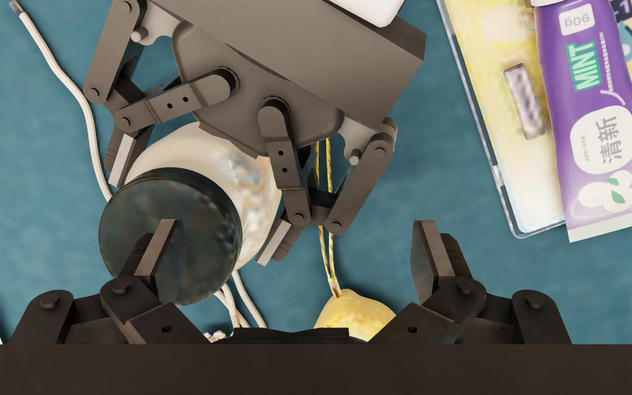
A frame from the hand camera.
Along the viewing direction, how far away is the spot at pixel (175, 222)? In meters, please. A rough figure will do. 0.19 m.
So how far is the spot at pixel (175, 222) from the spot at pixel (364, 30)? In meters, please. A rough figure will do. 0.10 m.
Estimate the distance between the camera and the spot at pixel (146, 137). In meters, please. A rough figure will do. 0.28 m.
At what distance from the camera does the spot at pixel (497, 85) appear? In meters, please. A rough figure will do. 0.30 m.
